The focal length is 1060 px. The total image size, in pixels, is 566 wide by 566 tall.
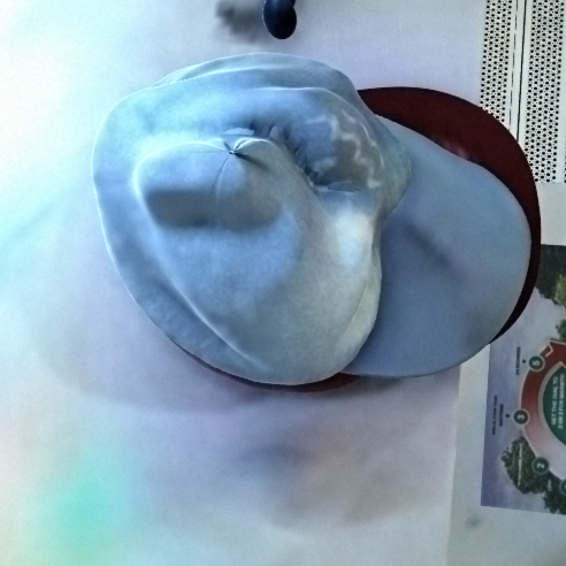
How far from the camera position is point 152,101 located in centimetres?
59.7

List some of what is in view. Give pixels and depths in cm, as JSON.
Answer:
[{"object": "light blue cap", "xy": [396, 223], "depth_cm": 60.3}]

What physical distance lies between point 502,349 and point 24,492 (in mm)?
372

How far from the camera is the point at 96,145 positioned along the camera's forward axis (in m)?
0.607

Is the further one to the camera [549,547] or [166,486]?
[549,547]

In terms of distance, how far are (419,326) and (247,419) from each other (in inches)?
5.06

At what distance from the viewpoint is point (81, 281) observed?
70.0 centimetres

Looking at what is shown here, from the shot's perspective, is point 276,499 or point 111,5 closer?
point 276,499

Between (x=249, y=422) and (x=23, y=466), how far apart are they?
148 millimetres

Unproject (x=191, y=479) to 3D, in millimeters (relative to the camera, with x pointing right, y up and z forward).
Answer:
(-57, -122, 661)

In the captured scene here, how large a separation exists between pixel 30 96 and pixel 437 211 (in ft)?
1.010

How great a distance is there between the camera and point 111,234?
0.617 m

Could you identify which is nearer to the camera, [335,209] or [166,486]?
[335,209]

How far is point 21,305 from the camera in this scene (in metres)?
0.701

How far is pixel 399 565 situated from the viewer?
2.076ft

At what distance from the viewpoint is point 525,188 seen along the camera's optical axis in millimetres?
669

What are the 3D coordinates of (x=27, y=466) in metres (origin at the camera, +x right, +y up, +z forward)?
(-0.164, -0.117, 0.676)

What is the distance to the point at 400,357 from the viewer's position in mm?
613
